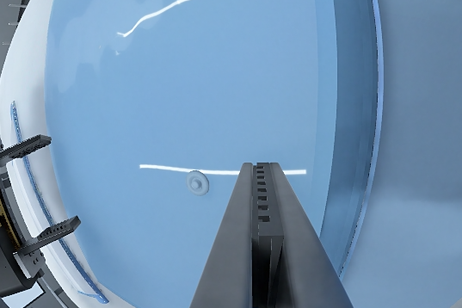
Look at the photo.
[request] Move the end effector until it points at pixel 36,181 — how far in each direction, sideways and vertical? In centimetres, please.
[reply] left by 29.8 and down by 5.3
[request] What's the offset between my fingertips and pixel 40,187, per axis of my own frame? In centimetres, please.
[reply] left by 28.2, down by 6.0 and forward by 8.1
[request] Hey, is the light blue document pouch located at 100,298 within 41cm of your fingertips right now?
[reply] yes
[request] whats the distance to pixel 40,180 from the gripper fingers
In centimetres, please. Leave out the unit.
[reply] 28.8
